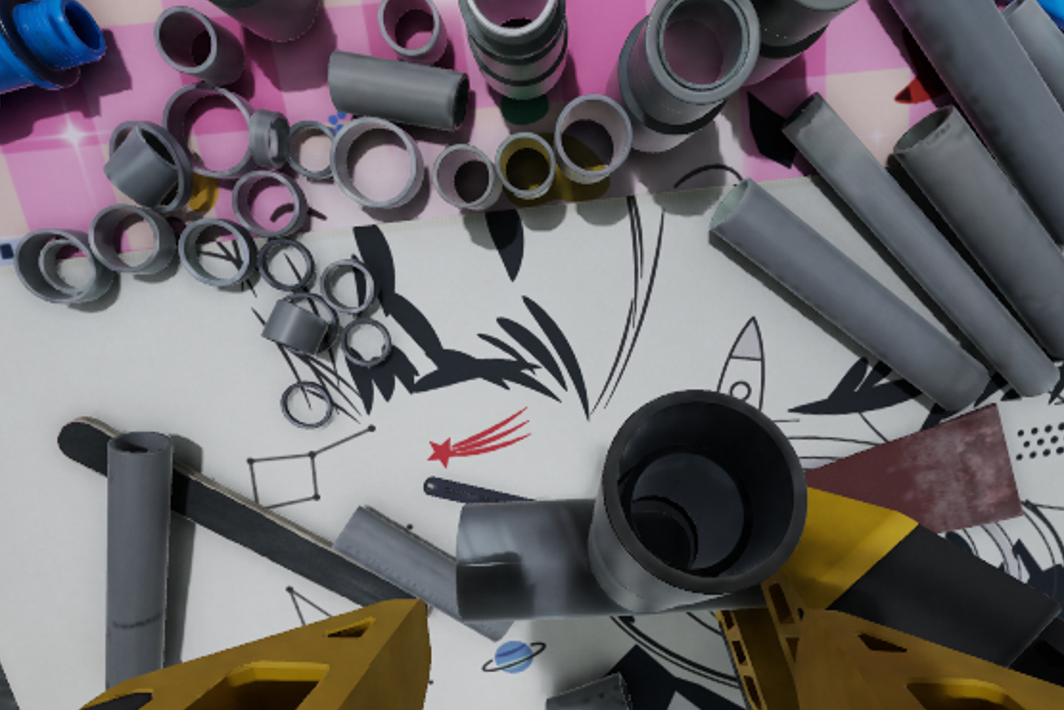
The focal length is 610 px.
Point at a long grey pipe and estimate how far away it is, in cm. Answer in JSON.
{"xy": [796, 252], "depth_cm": 24.8}
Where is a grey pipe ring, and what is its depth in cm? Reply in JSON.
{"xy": [340, 139], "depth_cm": 23.5}
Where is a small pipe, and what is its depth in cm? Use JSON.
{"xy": [231, 64], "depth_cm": 23.0}
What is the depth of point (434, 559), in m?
0.282
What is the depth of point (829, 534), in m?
0.147
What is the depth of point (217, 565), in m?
0.290
